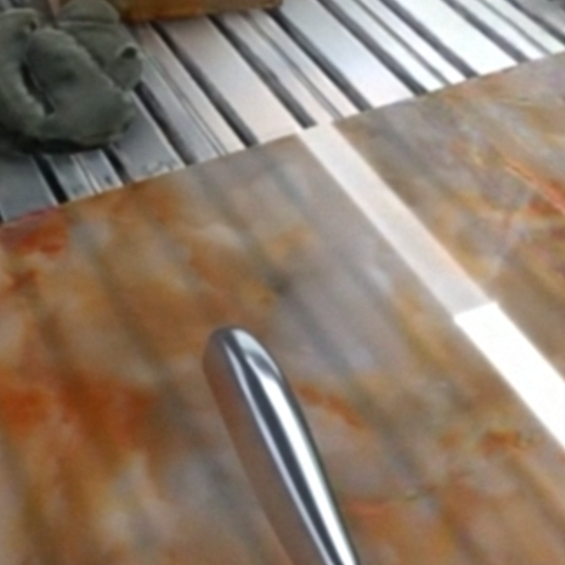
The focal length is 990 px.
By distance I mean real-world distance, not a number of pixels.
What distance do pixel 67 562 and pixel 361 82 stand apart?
385mm

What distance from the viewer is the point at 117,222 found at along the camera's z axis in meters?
0.547

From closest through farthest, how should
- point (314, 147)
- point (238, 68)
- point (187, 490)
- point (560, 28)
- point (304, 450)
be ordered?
point (304, 450) < point (187, 490) < point (314, 147) < point (238, 68) < point (560, 28)

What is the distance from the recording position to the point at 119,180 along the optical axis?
1.887 ft

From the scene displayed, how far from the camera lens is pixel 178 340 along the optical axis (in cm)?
48.4

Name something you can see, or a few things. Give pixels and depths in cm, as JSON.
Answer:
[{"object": "gray cloth", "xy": [88, 86], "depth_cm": 60.1}]

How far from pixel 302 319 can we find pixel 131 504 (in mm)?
136

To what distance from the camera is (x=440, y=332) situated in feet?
1.631

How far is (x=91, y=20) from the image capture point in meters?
0.647

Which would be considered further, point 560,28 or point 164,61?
point 560,28

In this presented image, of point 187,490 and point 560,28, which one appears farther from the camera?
point 560,28

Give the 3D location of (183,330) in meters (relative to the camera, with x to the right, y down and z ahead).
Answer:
(-0.049, 0.024, 0.489)

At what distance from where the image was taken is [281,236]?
0.544 m

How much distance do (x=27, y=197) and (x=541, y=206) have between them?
288 mm

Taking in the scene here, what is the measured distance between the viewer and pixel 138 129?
61.1cm

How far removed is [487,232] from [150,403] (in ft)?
0.703

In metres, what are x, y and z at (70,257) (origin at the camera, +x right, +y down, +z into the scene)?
(-0.113, -0.014, 0.525)

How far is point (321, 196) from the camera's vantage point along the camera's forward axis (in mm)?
571
